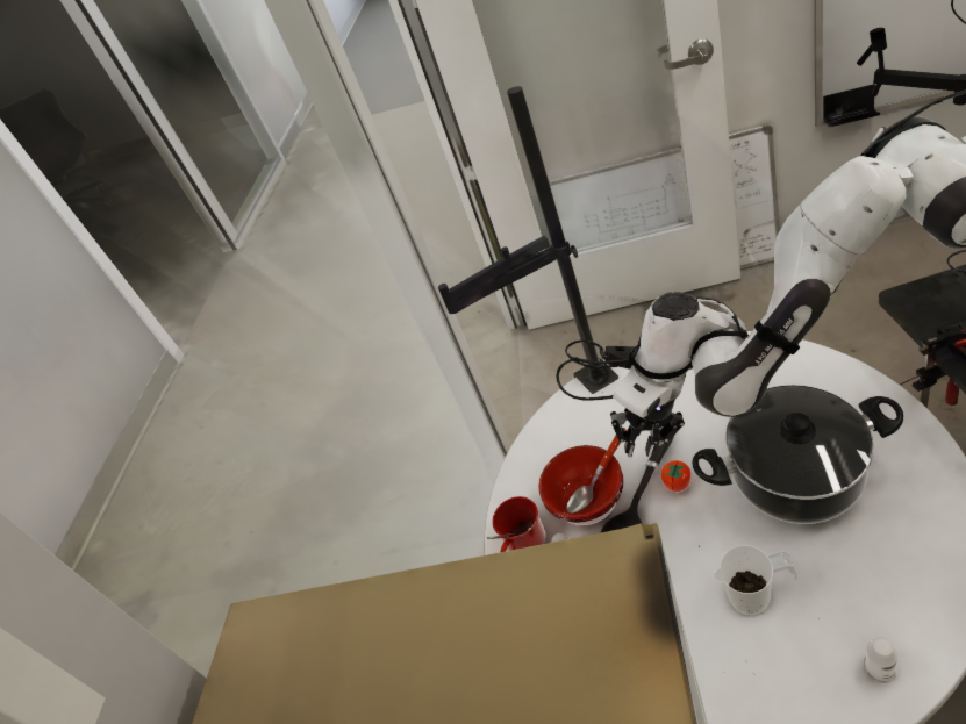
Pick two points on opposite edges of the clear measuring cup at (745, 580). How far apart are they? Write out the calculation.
Actual size ≈ 10.8 cm
Edge pixels: (727, 597), (776, 552)
Size in the image = √((776 − 727)² + (597 − 552)²) = 67 px
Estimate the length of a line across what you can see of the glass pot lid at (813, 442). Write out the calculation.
Actual size ≈ 24.4 cm
Edge pixels: (726, 442), (872, 442)
Size in the image = 872 − 726 = 146 px
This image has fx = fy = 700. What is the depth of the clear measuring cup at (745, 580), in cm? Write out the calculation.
Distance from the camera = focal length × actual size ÷ size in the image = 700 × 10.8 ÷ 67 = 112.8 cm
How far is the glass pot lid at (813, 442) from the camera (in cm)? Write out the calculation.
Distance from the camera = focal length × actual size ÷ size in the image = 700 × 24.4 ÷ 146 = 117.0 cm
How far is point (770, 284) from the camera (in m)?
2.834
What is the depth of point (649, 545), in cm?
50.8
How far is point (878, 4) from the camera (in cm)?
239.4
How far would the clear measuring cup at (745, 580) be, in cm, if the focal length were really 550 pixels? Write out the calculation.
Distance from the camera = focal length × actual size ÷ size in the image = 550 × 10.8 ÷ 67 = 88.7 cm
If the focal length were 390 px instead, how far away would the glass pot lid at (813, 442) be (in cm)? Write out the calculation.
Distance from the camera = focal length × actual size ÷ size in the image = 390 × 24.4 ÷ 146 = 65.2 cm
